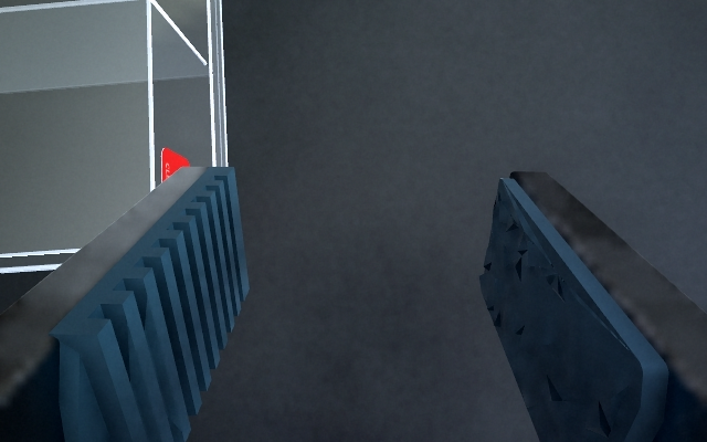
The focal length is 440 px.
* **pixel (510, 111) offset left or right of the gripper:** 55 mm to the right.
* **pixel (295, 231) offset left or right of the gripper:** 26 mm to the left.
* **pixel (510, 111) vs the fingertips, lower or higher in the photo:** Higher.
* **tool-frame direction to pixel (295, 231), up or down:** Down.
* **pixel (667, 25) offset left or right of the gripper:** 115 mm to the right.
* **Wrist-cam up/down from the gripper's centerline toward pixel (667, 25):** Up.
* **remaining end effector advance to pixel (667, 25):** 119 mm.
